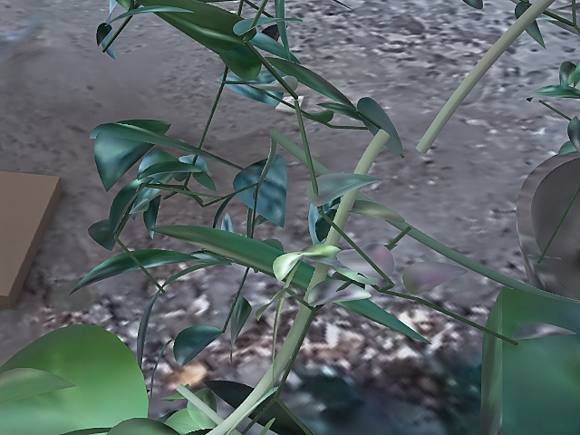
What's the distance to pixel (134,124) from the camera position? 312 mm.
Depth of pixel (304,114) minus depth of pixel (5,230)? -330 mm.
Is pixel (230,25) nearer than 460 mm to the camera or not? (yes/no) Yes.
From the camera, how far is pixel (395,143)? 319 mm.
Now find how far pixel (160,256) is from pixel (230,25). 107 mm.
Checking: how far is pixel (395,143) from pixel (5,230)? 479 mm.
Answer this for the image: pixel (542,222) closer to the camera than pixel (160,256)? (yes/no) No.
